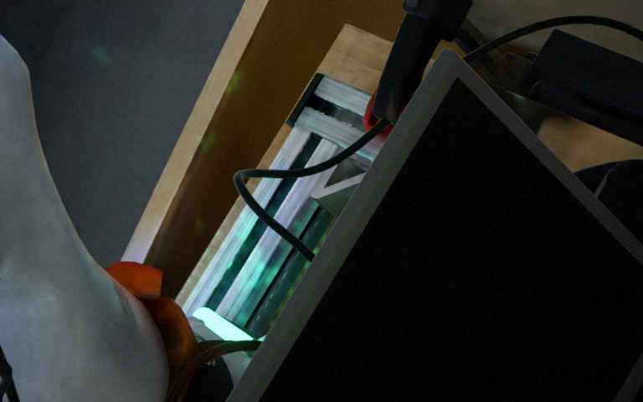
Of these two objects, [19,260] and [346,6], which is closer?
[19,260]

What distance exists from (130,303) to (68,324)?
60mm

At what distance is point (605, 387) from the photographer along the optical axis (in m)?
1.194

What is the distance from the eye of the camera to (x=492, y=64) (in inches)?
61.86

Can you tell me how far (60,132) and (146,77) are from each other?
3.16 inches

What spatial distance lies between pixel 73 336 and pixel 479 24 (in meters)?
1.260

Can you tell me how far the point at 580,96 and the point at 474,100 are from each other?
1.614 ft

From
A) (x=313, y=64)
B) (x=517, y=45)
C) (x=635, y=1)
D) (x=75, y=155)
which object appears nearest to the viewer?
(x=313, y=64)

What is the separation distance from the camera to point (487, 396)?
3.721 ft

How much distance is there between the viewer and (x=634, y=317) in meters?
1.194

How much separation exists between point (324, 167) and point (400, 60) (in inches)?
3.09

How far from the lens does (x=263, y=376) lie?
1.029 m

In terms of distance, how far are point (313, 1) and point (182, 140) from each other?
142mm

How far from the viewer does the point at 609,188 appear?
1.297 metres

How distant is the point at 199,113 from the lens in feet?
5.522

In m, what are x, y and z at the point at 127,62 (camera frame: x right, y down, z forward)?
(-0.150, -0.107, 1.965)

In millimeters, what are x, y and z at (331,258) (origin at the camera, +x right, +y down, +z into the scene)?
(4, 23, 1037)

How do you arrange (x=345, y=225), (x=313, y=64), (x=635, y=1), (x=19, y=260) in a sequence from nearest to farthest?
(x=345, y=225) < (x=19, y=260) < (x=313, y=64) < (x=635, y=1)

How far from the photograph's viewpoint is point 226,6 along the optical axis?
1.947 meters

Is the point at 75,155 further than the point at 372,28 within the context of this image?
Yes

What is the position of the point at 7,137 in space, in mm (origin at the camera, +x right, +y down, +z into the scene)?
(-150, -30, 1216)

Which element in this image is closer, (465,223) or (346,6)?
(465,223)

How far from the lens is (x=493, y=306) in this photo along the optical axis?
3.668 ft
